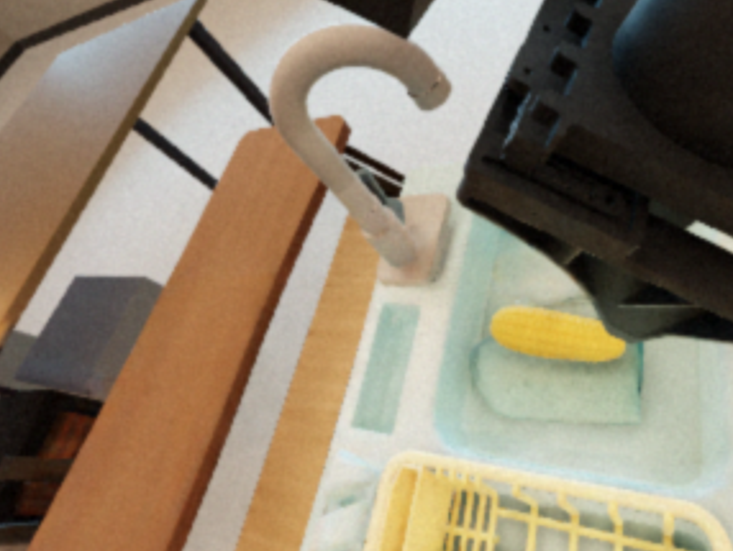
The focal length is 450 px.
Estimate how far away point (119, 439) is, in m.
0.37
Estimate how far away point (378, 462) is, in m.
0.29
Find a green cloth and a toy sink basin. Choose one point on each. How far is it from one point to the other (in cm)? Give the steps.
Green cloth: at (506, 388), depth ≈ 32.2 cm
Toy sink basin: at (413, 393), depth ≈ 30.1 cm
Offset across the image ≈ 6.5 cm
Depth offset = 32.2 - 30.1 = 2.1 cm
Total distance = sqrt(offset across the image^2 + depth offset^2) = sqrt(6.5^2 + 2.1^2) = 6.8 cm
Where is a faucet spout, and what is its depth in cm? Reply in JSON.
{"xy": [372, 44], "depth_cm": 20.2}
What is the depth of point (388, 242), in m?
0.32
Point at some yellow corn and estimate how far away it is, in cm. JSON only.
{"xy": [531, 326], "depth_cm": 30.9}
